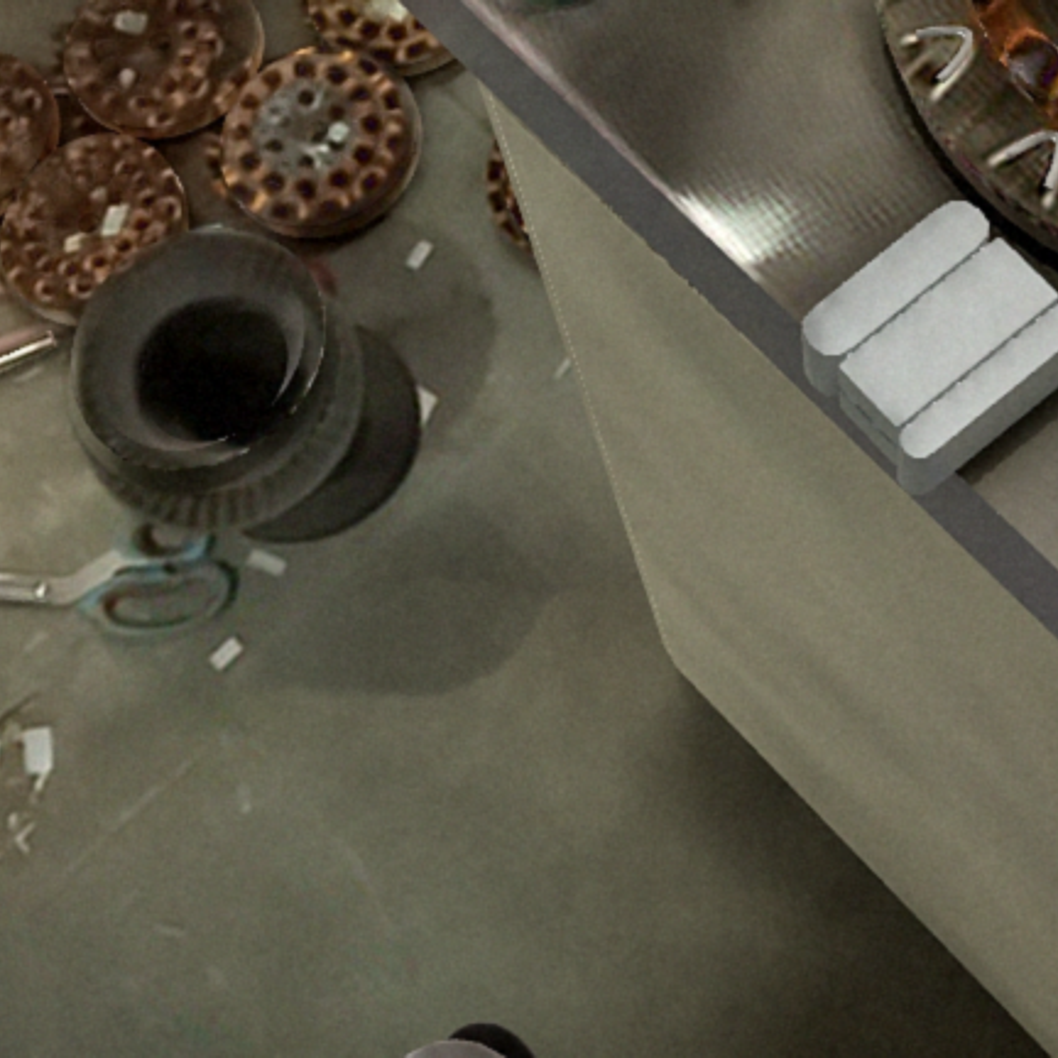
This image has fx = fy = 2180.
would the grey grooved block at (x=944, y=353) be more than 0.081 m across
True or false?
False
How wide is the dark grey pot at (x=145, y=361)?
0.161 m
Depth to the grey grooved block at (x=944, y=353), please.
0.404 m
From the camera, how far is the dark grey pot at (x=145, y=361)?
1.365 m
